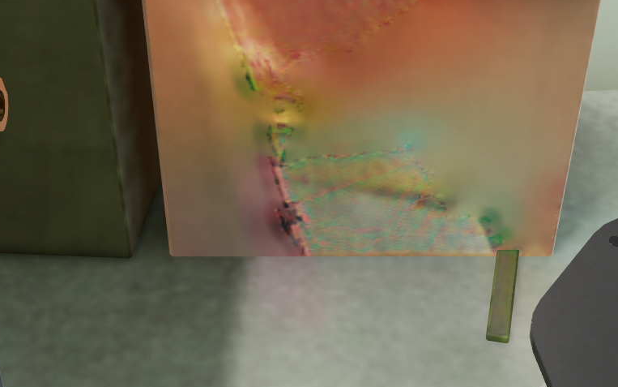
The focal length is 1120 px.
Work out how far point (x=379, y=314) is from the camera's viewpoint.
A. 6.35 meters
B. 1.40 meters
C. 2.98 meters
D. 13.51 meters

B.

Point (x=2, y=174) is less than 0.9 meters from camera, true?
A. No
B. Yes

A.

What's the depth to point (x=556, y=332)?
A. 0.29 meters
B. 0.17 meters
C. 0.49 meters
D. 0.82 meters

D.

